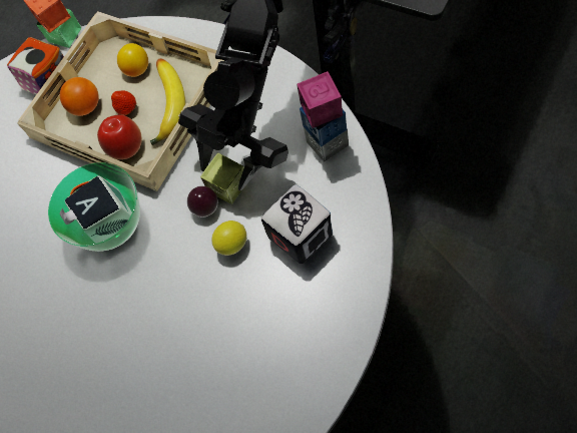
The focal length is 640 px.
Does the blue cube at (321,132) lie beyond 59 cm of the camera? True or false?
True

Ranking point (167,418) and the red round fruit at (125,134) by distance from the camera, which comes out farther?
The red round fruit at (125,134)

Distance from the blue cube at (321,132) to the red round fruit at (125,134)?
34.7 cm

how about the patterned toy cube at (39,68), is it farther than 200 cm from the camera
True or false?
False

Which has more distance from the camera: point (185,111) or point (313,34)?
Point (313,34)

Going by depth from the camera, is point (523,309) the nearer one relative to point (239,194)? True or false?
False

